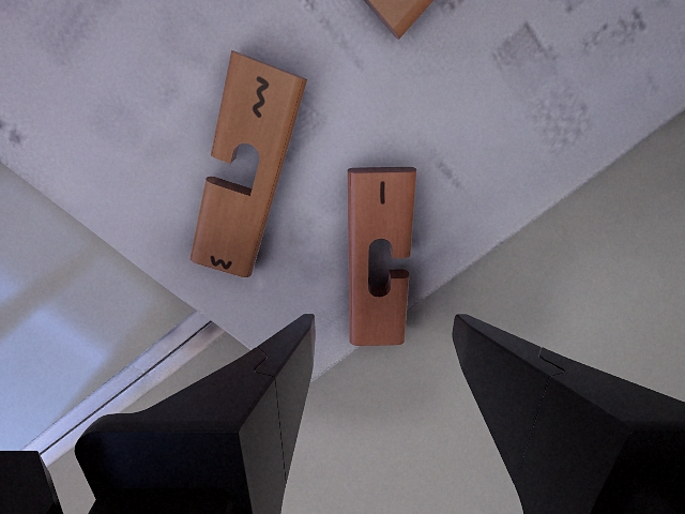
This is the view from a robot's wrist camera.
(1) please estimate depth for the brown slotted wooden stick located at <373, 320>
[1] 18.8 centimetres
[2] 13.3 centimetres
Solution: [1] 18.8 centimetres
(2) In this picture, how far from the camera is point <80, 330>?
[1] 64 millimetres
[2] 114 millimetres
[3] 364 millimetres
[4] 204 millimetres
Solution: [4] 204 millimetres
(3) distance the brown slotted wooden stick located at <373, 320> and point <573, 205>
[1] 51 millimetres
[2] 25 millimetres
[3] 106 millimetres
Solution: [3] 106 millimetres
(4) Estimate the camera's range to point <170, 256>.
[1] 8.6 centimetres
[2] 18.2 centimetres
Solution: [2] 18.2 centimetres
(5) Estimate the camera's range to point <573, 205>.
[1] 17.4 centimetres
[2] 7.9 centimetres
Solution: [1] 17.4 centimetres
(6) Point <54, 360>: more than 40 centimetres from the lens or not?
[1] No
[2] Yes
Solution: [1] No
